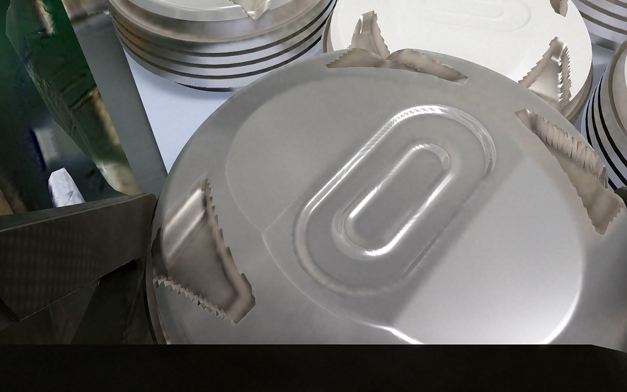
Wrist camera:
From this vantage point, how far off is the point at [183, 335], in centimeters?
8.6cm
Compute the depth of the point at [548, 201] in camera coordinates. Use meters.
0.091m
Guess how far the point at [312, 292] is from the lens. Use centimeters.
8.2cm
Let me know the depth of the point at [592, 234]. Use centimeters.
9.0cm
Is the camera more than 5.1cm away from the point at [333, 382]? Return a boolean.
False
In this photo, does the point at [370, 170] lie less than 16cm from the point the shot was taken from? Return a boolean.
True
